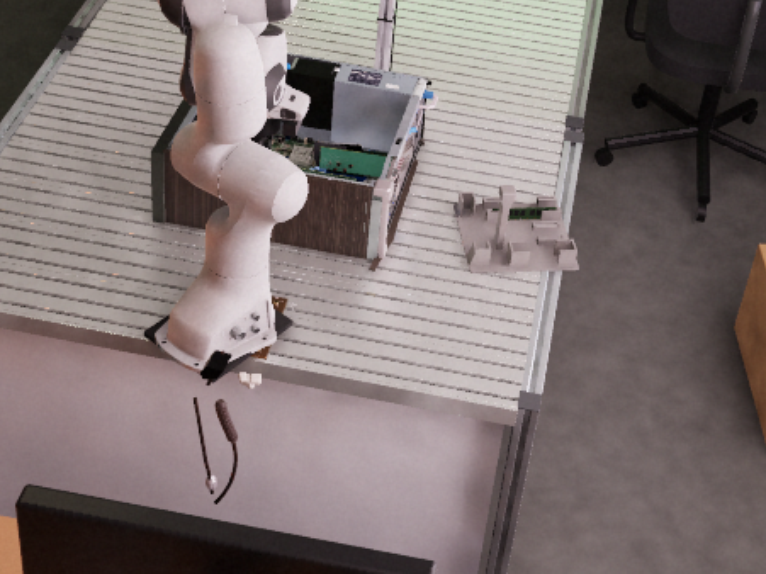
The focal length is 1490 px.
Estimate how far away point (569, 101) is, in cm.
341.7
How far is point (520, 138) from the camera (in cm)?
327.6
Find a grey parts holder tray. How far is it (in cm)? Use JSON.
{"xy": [490, 252], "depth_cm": 289.5}
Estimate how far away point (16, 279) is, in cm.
273.9
